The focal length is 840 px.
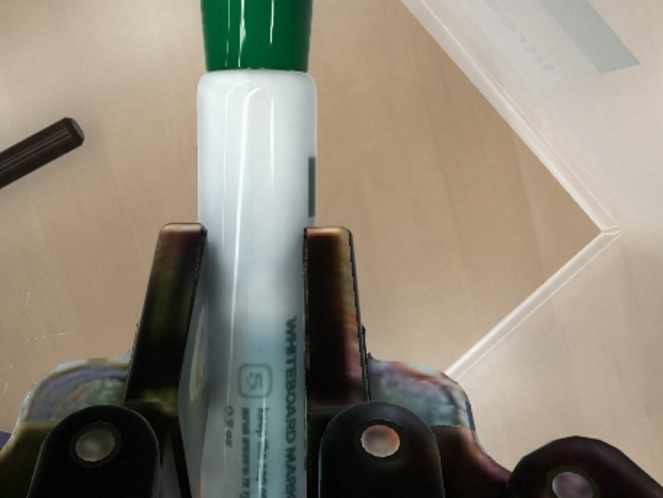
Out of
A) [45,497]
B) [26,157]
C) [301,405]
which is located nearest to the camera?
[45,497]

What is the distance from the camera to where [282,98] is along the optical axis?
11.6 cm

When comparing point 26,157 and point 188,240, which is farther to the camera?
point 26,157

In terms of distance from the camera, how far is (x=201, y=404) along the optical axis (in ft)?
0.37

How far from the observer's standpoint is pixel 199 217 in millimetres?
122

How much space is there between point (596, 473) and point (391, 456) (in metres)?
0.02

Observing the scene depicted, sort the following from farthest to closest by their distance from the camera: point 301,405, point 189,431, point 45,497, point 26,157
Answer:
point 26,157 → point 301,405 → point 189,431 → point 45,497

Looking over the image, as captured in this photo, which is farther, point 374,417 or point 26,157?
point 26,157

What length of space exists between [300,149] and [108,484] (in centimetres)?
5.5

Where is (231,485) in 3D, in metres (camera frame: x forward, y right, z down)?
(0.122, -0.015, 0.034)

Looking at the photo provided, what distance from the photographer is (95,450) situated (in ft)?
0.27

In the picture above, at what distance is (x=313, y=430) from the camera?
3.74 inches

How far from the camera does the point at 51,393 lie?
0.10m

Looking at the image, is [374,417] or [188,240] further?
[188,240]

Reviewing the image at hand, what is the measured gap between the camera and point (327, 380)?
96 millimetres

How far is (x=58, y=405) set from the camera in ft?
0.32

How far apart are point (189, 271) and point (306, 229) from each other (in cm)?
1.8

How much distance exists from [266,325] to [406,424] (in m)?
0.04

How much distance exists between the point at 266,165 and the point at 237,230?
1.0 centimetres

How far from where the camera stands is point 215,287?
0.392 ft

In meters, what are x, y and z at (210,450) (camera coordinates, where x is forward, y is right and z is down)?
(0.124, -0.018, 0.030)

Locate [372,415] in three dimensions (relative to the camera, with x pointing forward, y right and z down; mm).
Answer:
(89, 4, 18)
